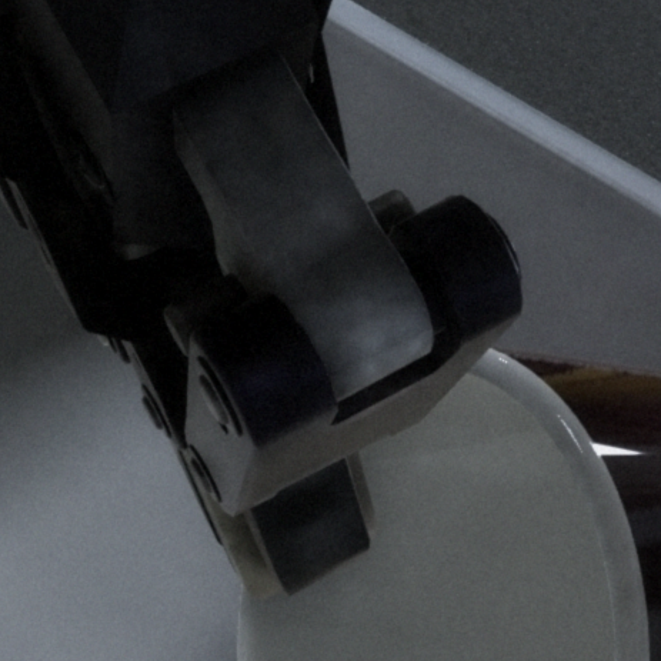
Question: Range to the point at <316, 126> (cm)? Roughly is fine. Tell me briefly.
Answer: About 13 centimeters.

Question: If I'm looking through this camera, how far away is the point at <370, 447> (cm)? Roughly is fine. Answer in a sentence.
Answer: That's 22 centimeters.

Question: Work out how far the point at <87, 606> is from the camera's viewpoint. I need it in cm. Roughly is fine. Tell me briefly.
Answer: Estimated at 25 centimeters.

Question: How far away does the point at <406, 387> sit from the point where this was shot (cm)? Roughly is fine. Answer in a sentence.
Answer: It's about 13 centimeters away.

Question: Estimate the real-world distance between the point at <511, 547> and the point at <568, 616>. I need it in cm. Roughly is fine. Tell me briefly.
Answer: approx 2 centimeters

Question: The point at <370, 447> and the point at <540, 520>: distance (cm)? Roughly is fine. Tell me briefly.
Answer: 4 centimeters

